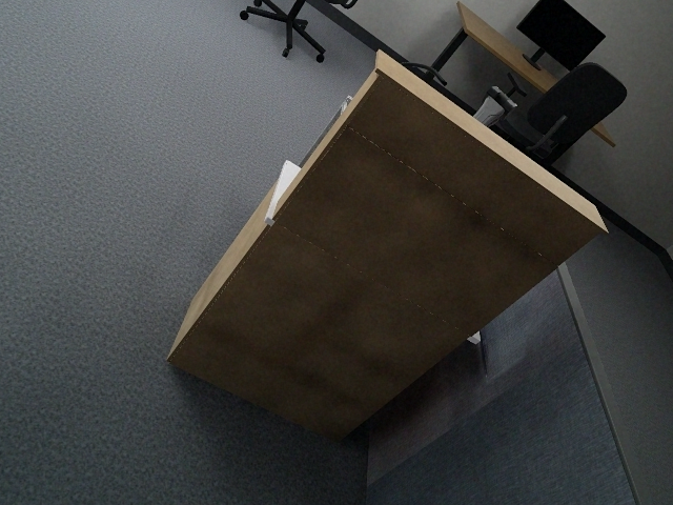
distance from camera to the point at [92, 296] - 1.69 m
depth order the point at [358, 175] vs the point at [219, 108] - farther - the point at [219, 108]
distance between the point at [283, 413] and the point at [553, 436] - 0.85 m
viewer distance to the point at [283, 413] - 1.79 m
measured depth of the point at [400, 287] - 1.43 m
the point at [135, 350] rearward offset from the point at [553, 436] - 0.40 m
